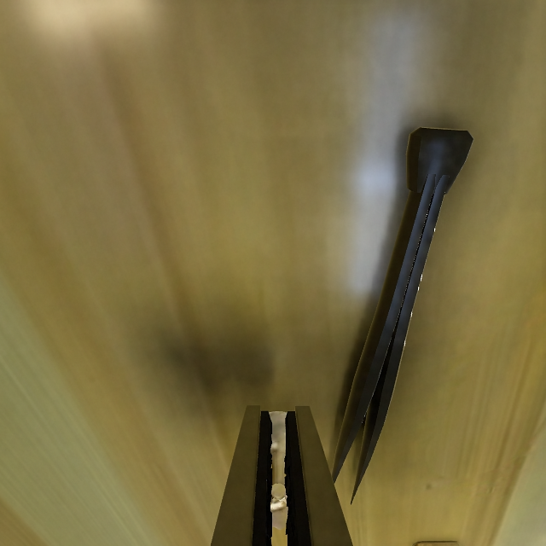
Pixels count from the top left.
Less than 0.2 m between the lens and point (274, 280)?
Yes.

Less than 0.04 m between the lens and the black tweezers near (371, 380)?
No.

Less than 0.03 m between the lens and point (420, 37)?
No.

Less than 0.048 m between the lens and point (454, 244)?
No.

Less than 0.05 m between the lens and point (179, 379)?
No.

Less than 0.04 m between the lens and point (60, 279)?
No.

